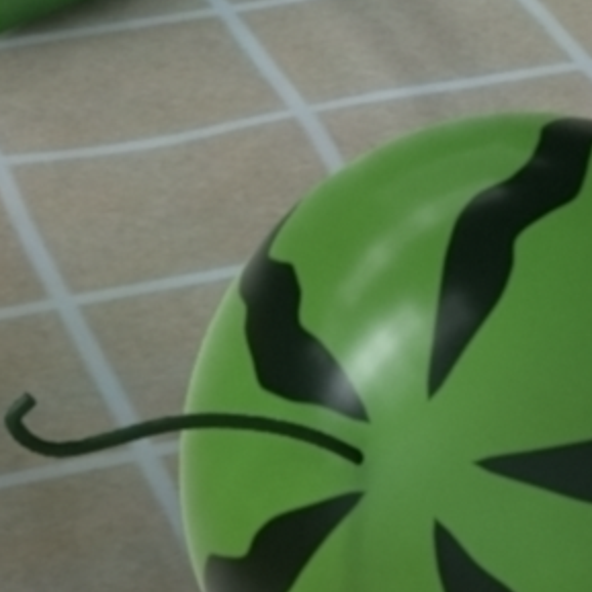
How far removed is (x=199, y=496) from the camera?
32.9 centimetres

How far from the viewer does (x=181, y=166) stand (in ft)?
1.56

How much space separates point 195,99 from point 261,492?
183mm

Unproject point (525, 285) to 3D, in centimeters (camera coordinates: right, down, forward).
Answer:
(2.2, -0.1, 31.0)

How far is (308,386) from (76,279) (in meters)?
0.14

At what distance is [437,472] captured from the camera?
0.31 m

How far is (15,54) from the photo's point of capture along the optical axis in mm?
508

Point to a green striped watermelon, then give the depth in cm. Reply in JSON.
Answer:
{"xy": [451, 451], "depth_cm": 30.7}

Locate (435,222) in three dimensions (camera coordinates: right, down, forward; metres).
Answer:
(0.014, -0.007, 0.316)

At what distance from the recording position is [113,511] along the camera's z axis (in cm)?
40.2

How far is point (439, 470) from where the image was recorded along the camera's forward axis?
30.7cm

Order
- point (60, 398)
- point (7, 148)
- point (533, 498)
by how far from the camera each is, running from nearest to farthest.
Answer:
point (533, 498), point (60, 398), point (7, 148)

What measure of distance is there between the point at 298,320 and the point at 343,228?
11 millimetres

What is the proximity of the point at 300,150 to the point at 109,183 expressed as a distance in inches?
1.13

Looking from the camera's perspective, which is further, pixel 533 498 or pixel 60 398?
pixel 60 398

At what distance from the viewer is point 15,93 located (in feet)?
1.63

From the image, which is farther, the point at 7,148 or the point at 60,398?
the point at 7,148

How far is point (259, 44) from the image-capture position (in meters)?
0.51
